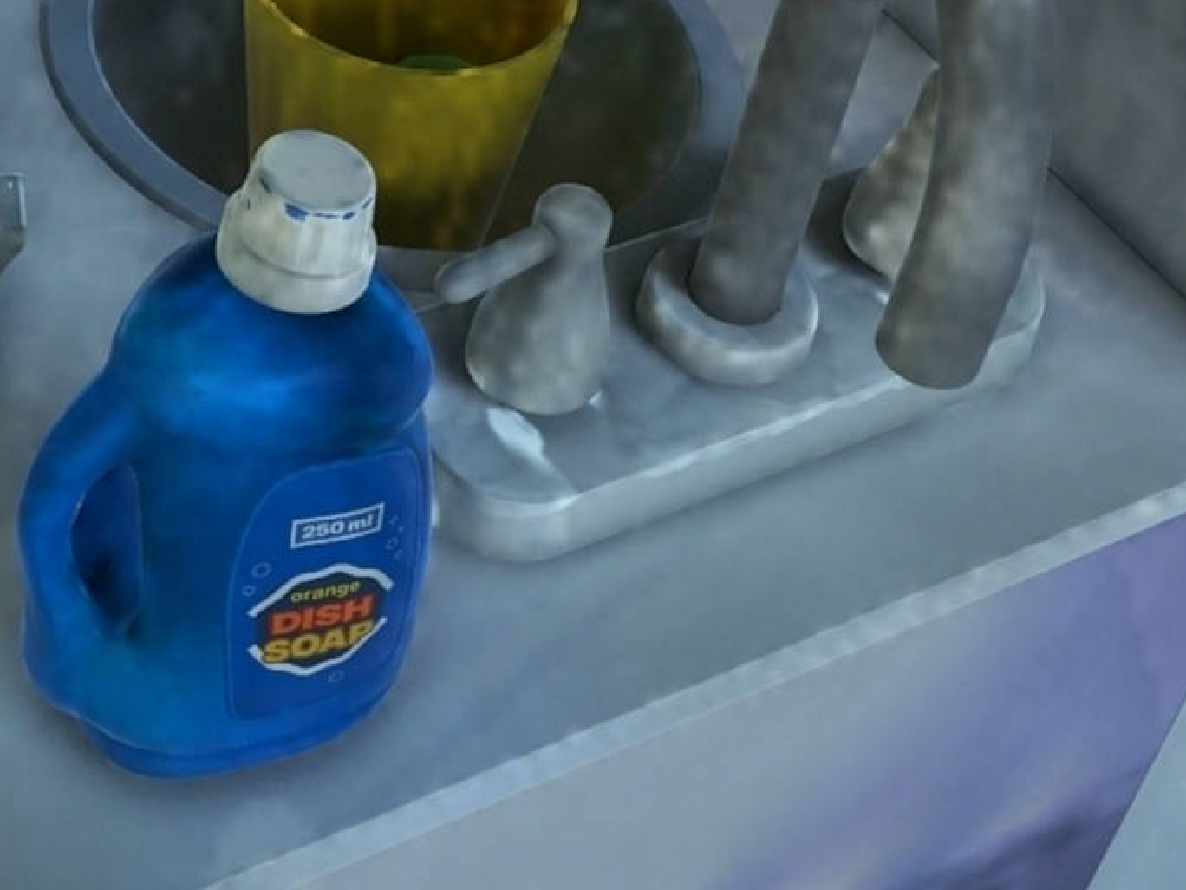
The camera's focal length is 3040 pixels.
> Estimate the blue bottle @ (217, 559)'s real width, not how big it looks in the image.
Around 7.3 cm.
